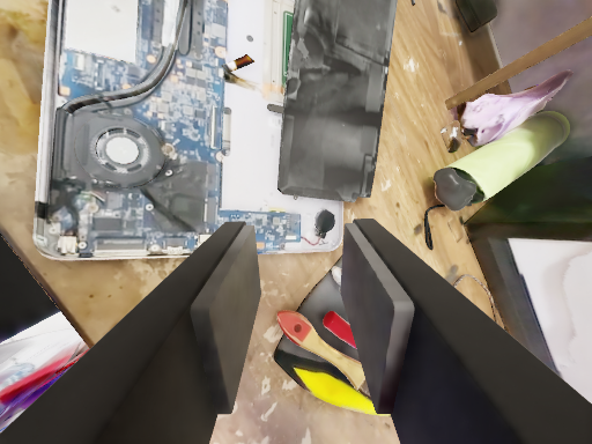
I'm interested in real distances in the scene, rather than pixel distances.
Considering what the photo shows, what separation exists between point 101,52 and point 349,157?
210 mm

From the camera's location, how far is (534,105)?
0.866 ft

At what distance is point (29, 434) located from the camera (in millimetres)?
17

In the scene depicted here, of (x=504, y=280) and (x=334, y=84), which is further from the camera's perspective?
(x=504, y=280)

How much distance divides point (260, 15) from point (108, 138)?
171mm

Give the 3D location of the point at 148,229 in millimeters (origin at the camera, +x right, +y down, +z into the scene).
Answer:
(-111, 6, 156)

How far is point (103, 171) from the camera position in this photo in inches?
5.76

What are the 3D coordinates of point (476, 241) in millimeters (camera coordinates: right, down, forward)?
(251, 26, 288)

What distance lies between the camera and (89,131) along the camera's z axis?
0.473 ft

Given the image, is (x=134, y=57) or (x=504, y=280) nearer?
(x=134, y=57)

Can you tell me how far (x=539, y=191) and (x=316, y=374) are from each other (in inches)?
14.17

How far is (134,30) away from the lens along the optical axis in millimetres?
154

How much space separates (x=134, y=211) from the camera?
15.3cm

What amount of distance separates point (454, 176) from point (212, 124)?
25.4 cm

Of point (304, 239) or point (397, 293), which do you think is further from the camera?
point (304, 239)

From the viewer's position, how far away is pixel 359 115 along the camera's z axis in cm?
21.4

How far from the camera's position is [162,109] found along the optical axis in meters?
0.160
